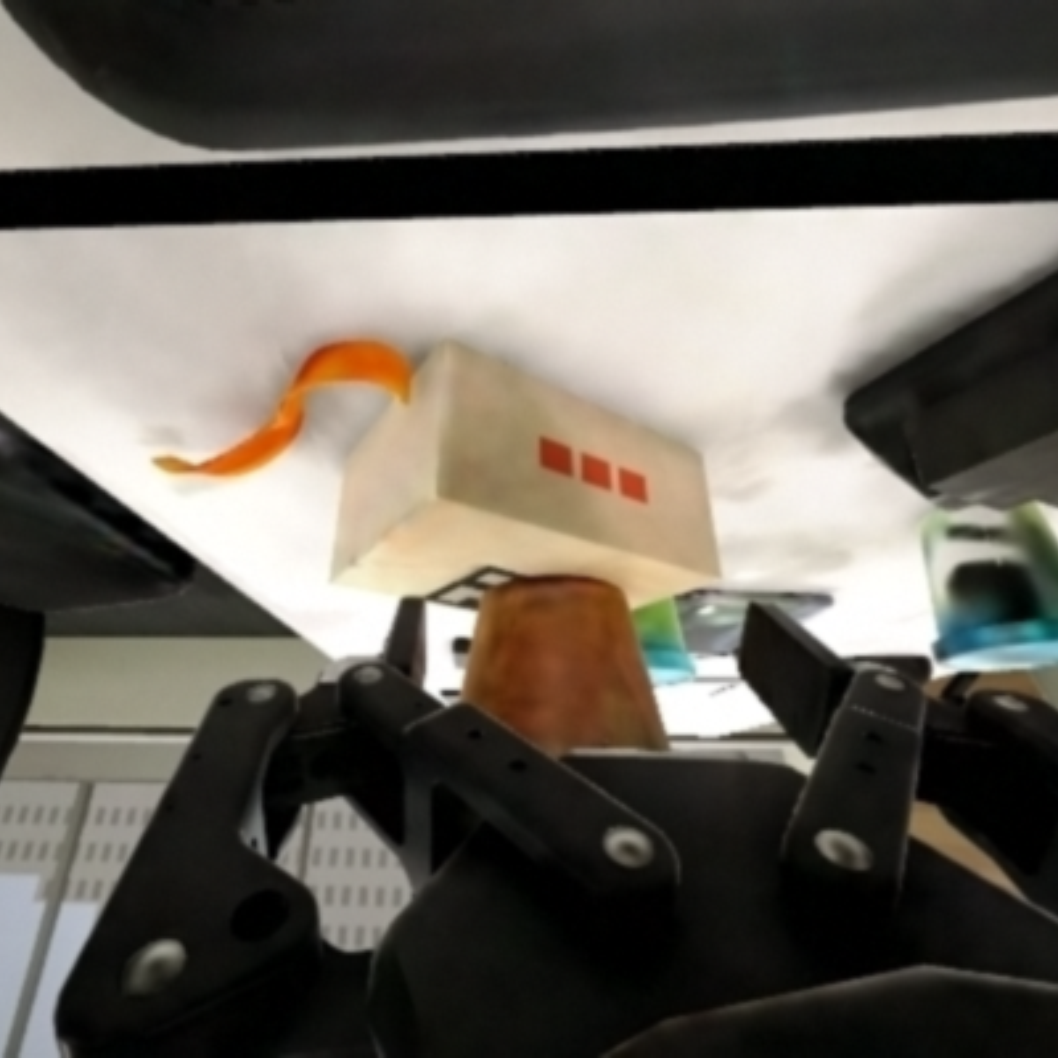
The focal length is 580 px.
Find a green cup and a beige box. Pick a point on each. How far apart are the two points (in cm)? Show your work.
Green cup: pixel (1032, 583), depth ≈ 26.9 cm
Beige box: pixel (540, 466), depth ≈ 19.9 cm
Difference in the image plane ≈ 23.9 cm
Depth difference = 26.9 - 19.9 = 7.0 cm
Total distance = sqrt(difference in the image plane^2 + depth difference^2) = sqrt(23.9^2 + 7.0^2) = 24.9 cm
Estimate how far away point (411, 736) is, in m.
0.089
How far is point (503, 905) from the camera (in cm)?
6.7
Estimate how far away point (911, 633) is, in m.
0.545
